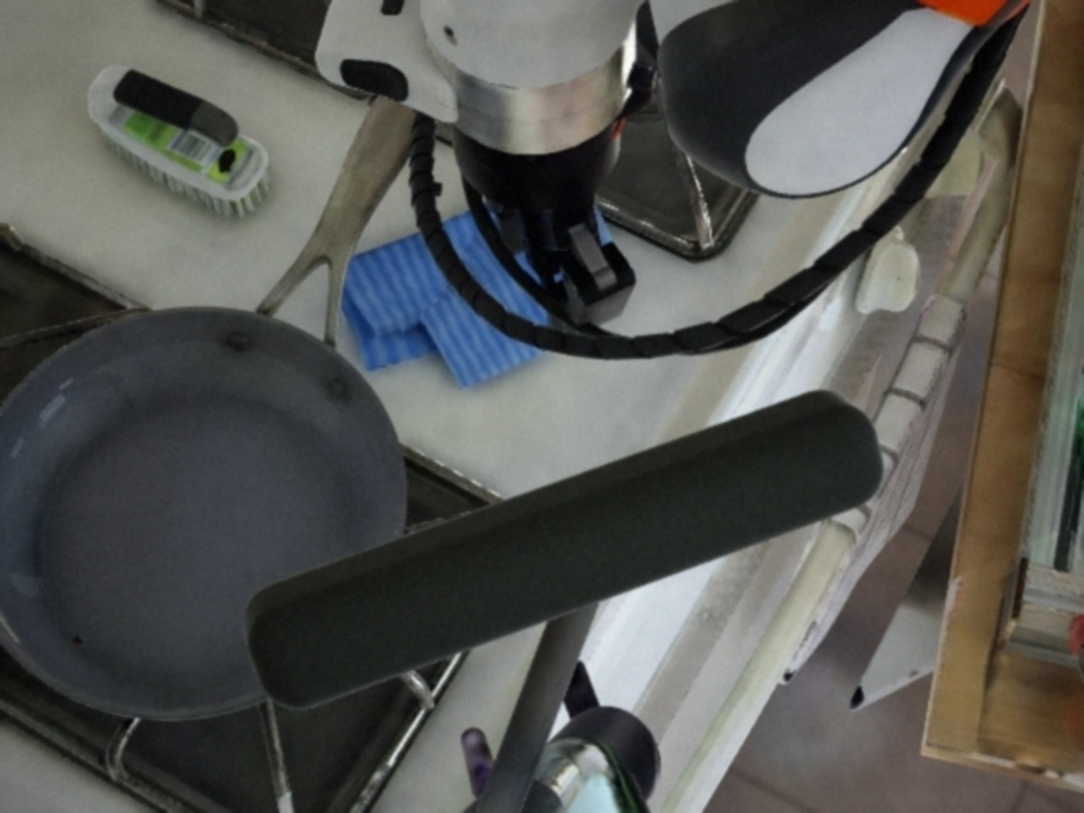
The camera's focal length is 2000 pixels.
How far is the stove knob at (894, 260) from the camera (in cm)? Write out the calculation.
Physical size ≈ 4.6 cm
Endpoints: (883, 307), (902, 230)
Size in pixels = √((902 - 883)² + (307 - 230)²) = 79 px
Depth = focal length · physical size / size in pixels = 2000 · 4.6 / 79 = 116.5 cm
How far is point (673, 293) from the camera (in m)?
1.075
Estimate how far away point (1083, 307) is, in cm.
114.6
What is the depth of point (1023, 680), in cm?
109.0
